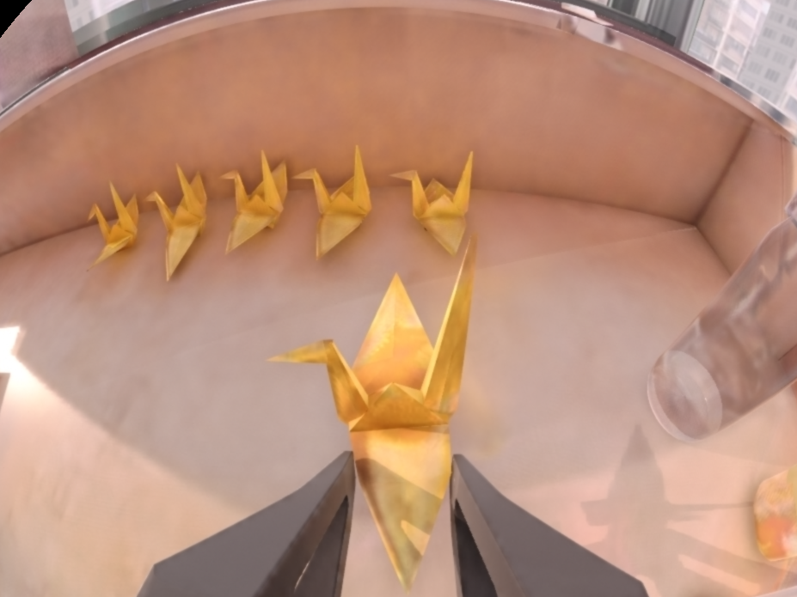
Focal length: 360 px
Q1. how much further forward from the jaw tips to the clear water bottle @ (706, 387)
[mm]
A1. 34 millimetres.

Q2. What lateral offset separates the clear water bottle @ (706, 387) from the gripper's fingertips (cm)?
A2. Right: 15.4 centimetres.

